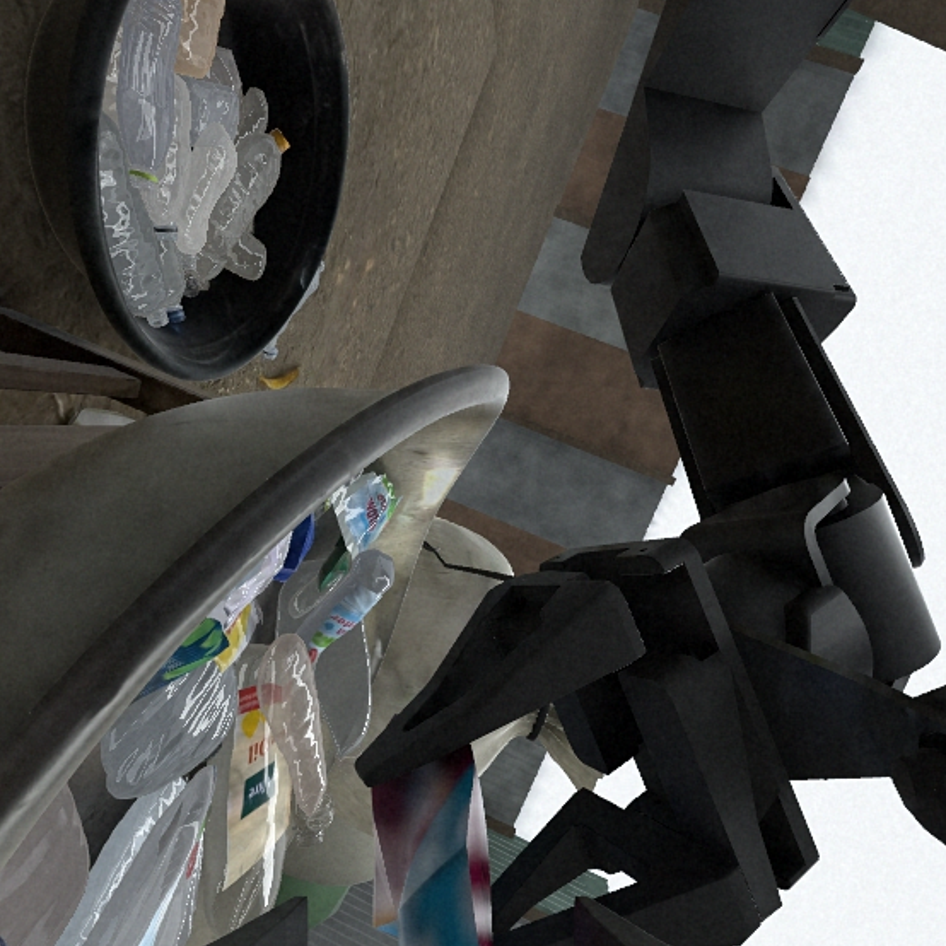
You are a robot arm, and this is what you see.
Q: Robot, is pixel (383, 735) under 11 centimeters from your finger tips?
[A] No [B] Yes
A: B
Q: Please say distance from gripper finger tip until the narrow water bottle seen at (352, 588).
[A] 69.1 centimeters [B] 21.9 centimeters [C] 38.9 centimeters [D] 122.9 centimeters
A: C
Q: Advance the TCP 6 centimeters along its approach direction: would it remain short of pixel (482, 683)?
[A] Yes [B] No
A: B
Q: How far across, left or right, is pixel (482, 683) from the jaws?
A: Right: 1.0 centimeters
